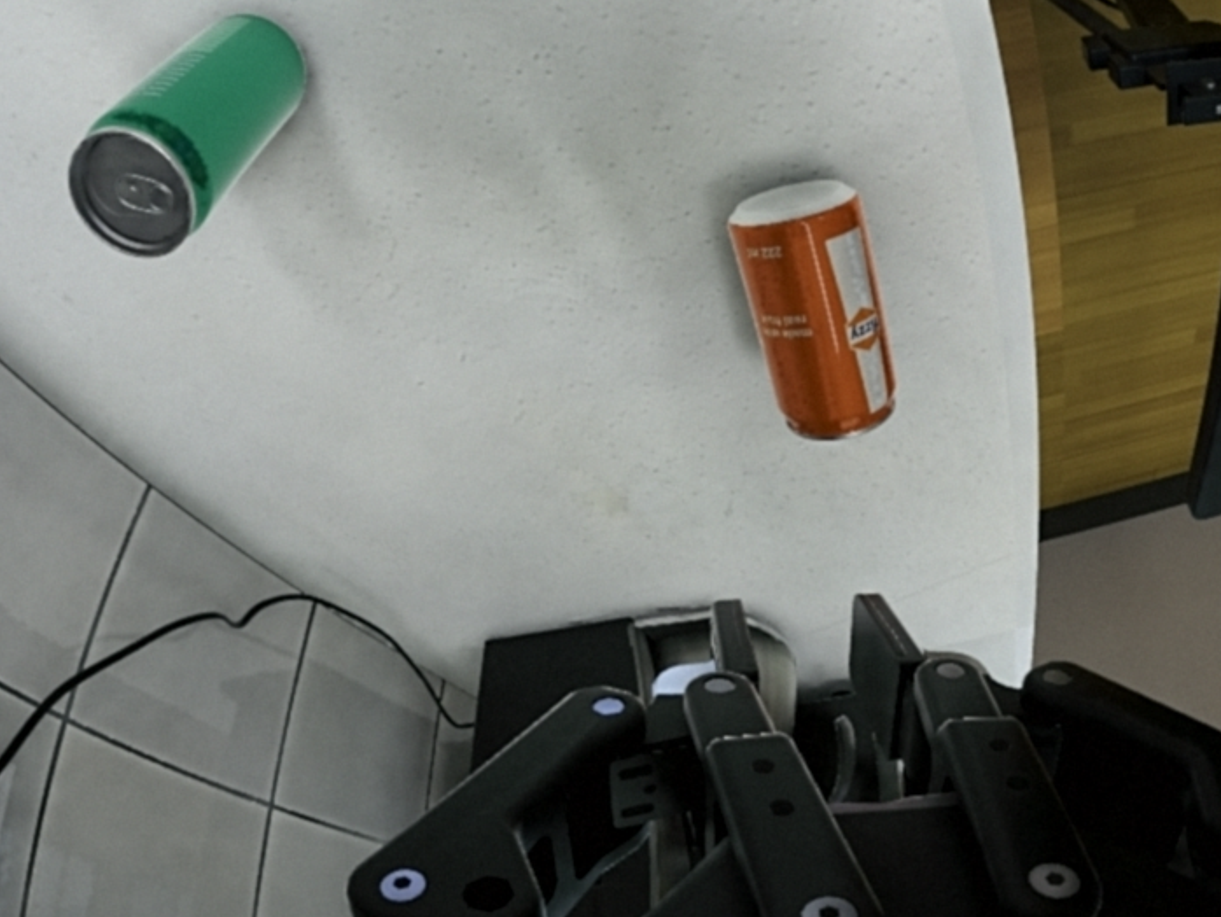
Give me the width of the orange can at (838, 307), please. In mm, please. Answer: roughly 56 millimeters
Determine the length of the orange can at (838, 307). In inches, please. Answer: Approximately 4.5 inches.
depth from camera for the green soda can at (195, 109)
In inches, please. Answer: I'd estimate 7.4 inches.
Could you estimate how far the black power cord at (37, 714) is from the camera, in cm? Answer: 31.4 centimeters, roughly.
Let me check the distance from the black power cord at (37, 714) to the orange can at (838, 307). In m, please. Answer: 0.489 meters
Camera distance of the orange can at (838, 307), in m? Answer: Its depth is about 0.287 meters.
